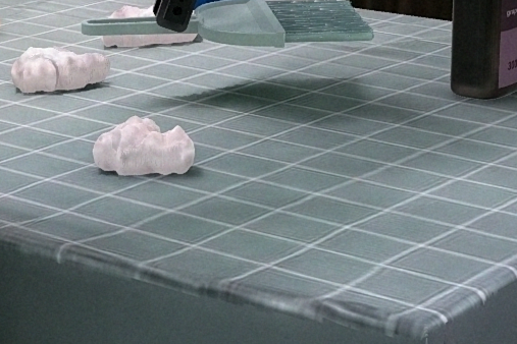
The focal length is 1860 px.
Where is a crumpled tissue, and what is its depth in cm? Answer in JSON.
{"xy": [132, 141], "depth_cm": 112.2}
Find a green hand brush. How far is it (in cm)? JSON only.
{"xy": [285, 18], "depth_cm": 128.6}
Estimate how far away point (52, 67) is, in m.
1.311
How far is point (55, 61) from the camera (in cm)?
131.8
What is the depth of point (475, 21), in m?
1.290
